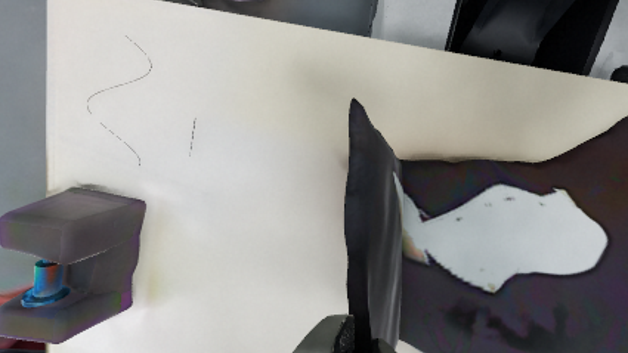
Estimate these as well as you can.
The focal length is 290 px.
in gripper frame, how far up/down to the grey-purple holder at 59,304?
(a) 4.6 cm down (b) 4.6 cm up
a
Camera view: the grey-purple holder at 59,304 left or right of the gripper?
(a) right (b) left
b
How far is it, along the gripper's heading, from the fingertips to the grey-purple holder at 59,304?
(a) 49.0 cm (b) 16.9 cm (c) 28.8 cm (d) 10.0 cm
d
